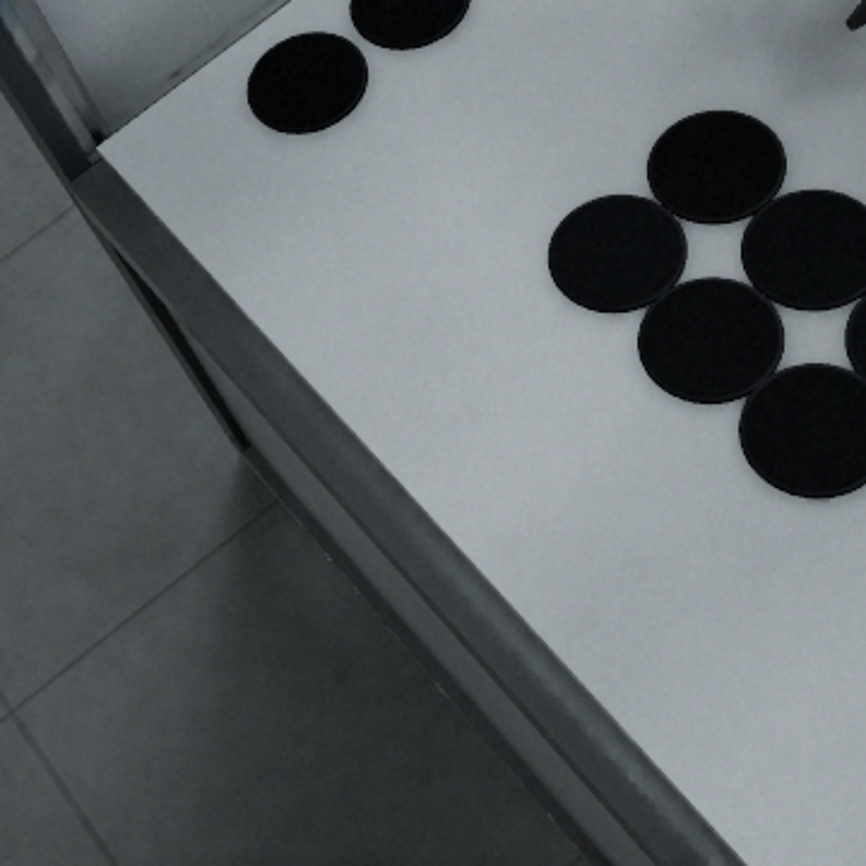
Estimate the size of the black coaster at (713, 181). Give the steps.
Real span ~ 11.2 cm
Edge pixels: (647, 168), (786, 168)
Span in the image = 786 - 647 = 139 px
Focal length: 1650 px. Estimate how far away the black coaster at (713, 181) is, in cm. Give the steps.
Depth = focal length * real span / span in the image = 1650 * 11.2 / 139 = 132.9 cm
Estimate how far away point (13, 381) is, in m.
2.323
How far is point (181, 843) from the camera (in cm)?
197.4
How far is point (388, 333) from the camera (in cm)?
136.0
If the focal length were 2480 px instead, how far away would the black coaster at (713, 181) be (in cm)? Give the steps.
Depth = focal length * real span / span in the image = 2480 * 11.2 / 139 = 199.8 cm
